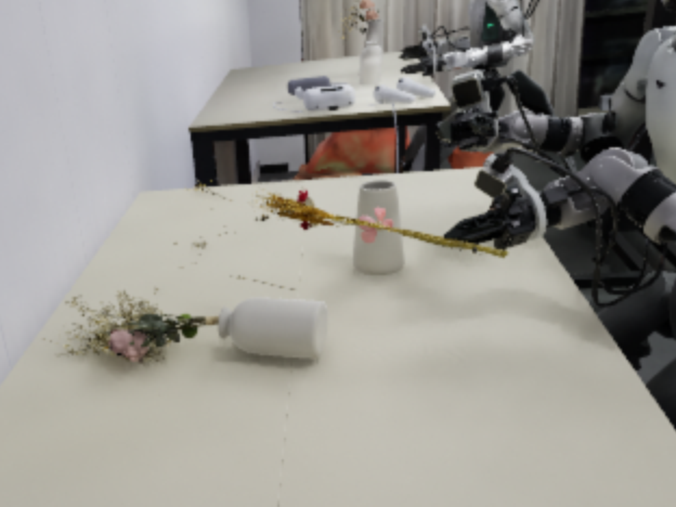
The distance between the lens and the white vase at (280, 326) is 0.992 meters.
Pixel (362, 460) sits 0.815 meters from the camera.
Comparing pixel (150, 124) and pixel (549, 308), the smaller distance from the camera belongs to pixel (549, 308).
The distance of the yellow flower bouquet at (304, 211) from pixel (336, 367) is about 0.218 meters.
